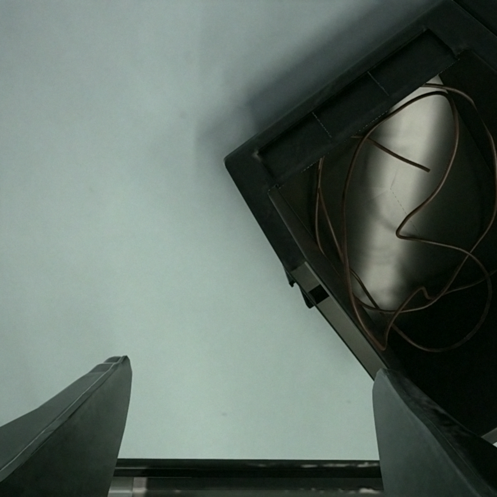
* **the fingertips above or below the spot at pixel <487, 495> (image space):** above
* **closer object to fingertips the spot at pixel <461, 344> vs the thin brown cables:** the thin brown cables
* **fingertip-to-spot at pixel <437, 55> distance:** 16.4 cm
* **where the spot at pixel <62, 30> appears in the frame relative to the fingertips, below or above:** above
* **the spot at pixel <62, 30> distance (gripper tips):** 19.2 cm
